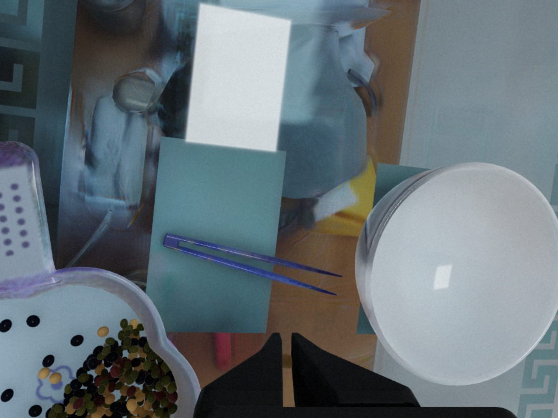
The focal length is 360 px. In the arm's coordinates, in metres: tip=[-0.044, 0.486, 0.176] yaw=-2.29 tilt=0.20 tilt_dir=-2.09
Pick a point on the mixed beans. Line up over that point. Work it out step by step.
Mixed beans: pixel (84, 402)
Going straight down, the gripper lands at: (253, 280)
Error right in the picture ≈ -0.097 m
Error up in the picture ≈ -0.057 m
Picture right, in the arm's axes = (cos(yaw), sin(yaw)) = (cos(-2.29), sin(-2.29)) = (-0.659, -0.752)
Picture up, in the arm's axes = (-sin(yaw), cos(yaw)) = (0.752, -0.659)
Move = error right × picture right + error up × picture up = -0.097 × (-0.659, -0.752) + (-0.057) × (0.752, -0.659) = (0.021, 0.111) m
Target = tip + move = (-0.044, 0.486) + (0.021, 0.111) = (-0.023, 0.597) m
Distance to move = √(0.021² + 0.111²) = 0.113 m
Lined up to begin with (within 0.02 m)? 0.113 ≥ 0.02, so no
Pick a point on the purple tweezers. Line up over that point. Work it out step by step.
Purple tweezers: pixel (173, 238)
Going straight down, the gripper lands at: (253, 280)
Error right in the picture ≈ -0.049 m
Error up in the picture ≈ 0.032 m
Picture right, in the arm's axes = (cos(yaw), sin(yaw)) = (cos(-2.29), sin(-2.29)) = (-0.659, -0.752)
Picture up, in the arm's axes = (-sin(yaw), cos(yaw)) = (0.752, -0.659)
Move = error right × picture right + error up × picture up = -0.049 × (-0.659, -0.752) + 0.032 × (0.752, -0.659) = (0.056, 0.016) m
Target = tip + move = (-0.044, 0.486) + (0.056, 0.016) = (0.012, 0.502) m
Distance to move = √(0.056² + 0.016²) = 0.058 m
Lined up to begin with (within 0.02 m)? 0.058 ≥ 0.02, so no
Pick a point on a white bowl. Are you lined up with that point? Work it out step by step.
White bowl: pixel (468, 255)
Going straight down, the gripper lands at: (253, 280)
Error right in the picture ≈ 0.143 m
Error up in the picture ≈ 0.013 m
Picture right, in the arm's axes = (cos(yaw), sin(yaw)) = (cos(-2.29), sin(-2.29)) = (-0.659, -0.752)
Picture up, in the arm's axes = (-sin(yaw), cos(yaw)) = (0.752, -0.659)
Move = error right × picture right + error up × picture up = 0.143 × (-0.659, -0.752) + 0.013 × (0.752, -0.659) = (-0.084, -0.116) m
Target = tip + move = (-0.044, 0.486) + (-0.084, -0.116) = (-0.128, 0.370) m
Distance to move = √((-0.084)² + (-0.116)²) = 0.143 m
Lined up (within 0.02 m)? 0.143 ≥ 0.02, so no
